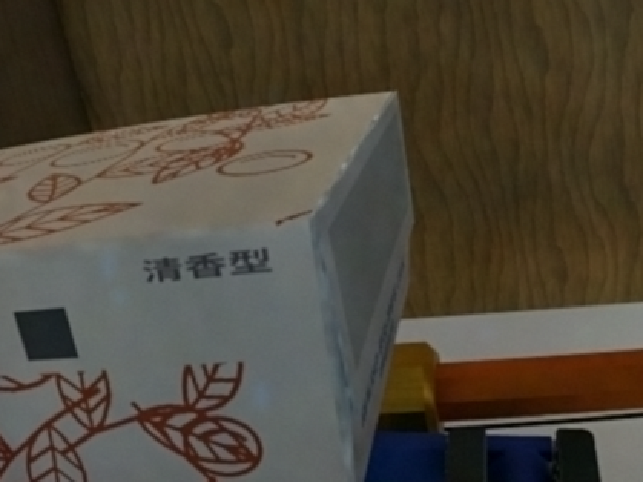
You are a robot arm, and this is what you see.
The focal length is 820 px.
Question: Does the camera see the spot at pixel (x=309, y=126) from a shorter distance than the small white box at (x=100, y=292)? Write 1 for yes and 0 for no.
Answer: 0

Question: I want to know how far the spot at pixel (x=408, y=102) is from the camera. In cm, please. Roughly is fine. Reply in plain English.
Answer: The spot at pixel (x=408, y=102) is at a depth of 21 cm.

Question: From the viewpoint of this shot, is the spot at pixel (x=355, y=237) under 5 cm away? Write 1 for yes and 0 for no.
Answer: 0

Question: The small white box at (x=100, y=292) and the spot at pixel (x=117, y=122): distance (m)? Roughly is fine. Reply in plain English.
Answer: Measured point to point, the small white box at (x=100, y=292) and the spot at pixel (x=117, y=122) are 0.15 m apart.

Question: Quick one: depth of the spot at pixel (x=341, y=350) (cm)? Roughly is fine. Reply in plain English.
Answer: From where the picture was taken, the spot at pixel (x=341, y=350) is about 8 cm away.

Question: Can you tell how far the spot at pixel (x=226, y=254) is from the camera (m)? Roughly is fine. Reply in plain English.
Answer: The camera sees the spot at pixel (x=226, y=254) at a depth of 0.08 m.

